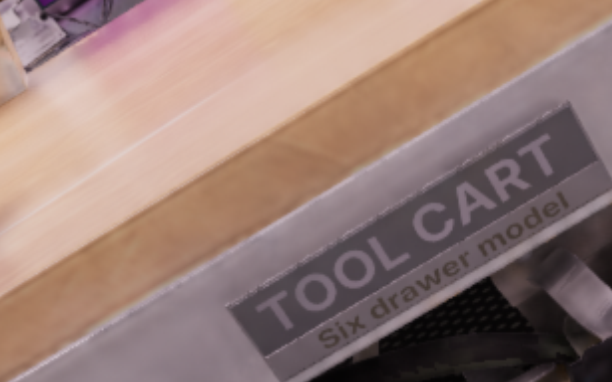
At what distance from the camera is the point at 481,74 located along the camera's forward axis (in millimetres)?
252

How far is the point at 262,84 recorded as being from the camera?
0.989 feet

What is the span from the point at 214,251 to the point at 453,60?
0.230 feet

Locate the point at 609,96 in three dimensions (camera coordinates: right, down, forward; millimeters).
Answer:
(69, -22, 254)

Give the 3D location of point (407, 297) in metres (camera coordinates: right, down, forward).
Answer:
(0.024, 0.025, 0.267)

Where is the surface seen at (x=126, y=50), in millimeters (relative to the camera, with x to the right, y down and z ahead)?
(-82, -65, 530)

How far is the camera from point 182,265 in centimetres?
26.4

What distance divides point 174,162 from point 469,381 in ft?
0.390

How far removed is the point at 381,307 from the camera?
267mm

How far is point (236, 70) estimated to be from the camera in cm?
33.8

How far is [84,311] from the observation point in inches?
10.51

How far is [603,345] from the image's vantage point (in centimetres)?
26.9

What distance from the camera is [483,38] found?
25.0cm

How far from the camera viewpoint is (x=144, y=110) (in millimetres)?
368

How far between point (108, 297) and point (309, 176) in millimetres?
55

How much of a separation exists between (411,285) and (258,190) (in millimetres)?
43

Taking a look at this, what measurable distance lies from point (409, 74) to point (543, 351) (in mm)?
114
